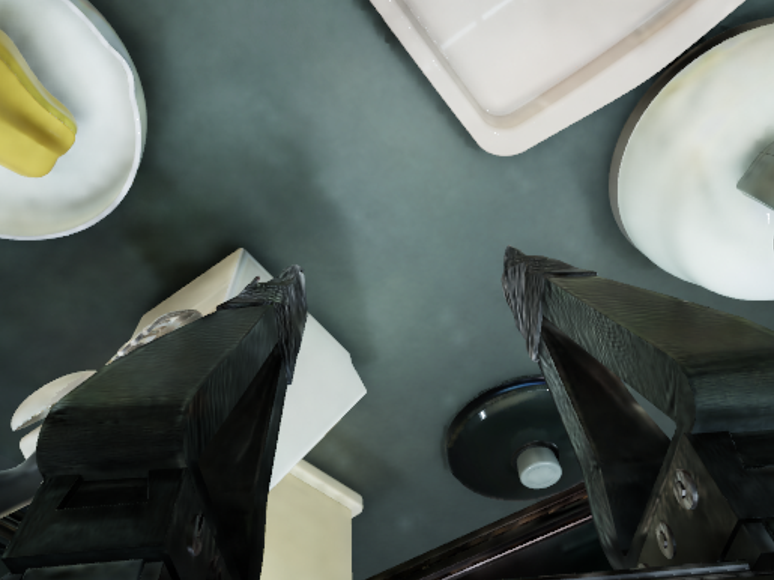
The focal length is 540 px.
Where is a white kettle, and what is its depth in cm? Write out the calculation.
Location: (719, 125)
Edges: (738, 25), (738, 298)
Size in the image = 298 - 25 = 273 px
Actual size: about 11.6 cm
Distance = focal length * actual size / size in the image = 540 * 11.6 / 273 = 22.9 cm
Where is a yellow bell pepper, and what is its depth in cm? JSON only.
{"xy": [21, 116], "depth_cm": 20.5}
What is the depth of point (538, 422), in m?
0.340
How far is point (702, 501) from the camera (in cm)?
7.2
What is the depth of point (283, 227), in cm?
27.4
